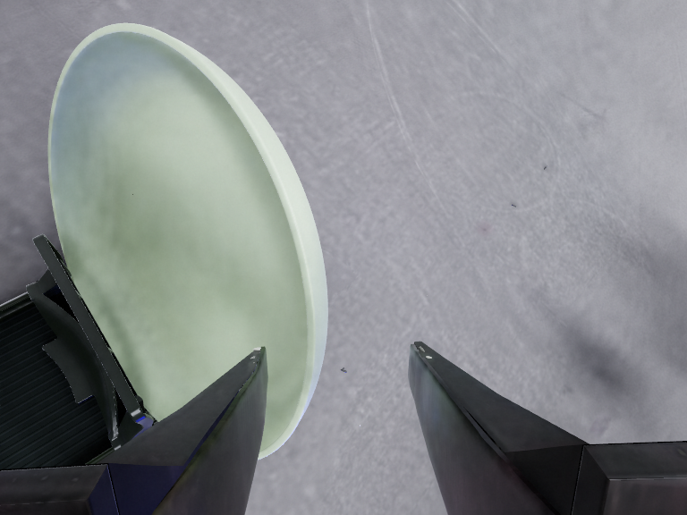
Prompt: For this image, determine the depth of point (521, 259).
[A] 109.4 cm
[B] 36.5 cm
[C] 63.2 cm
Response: B

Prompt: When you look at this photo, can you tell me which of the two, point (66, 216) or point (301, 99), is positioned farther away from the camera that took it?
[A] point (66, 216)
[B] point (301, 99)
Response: B

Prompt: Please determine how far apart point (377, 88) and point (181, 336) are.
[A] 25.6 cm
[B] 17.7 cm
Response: A

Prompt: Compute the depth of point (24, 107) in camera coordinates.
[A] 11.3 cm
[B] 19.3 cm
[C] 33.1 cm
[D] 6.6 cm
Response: C

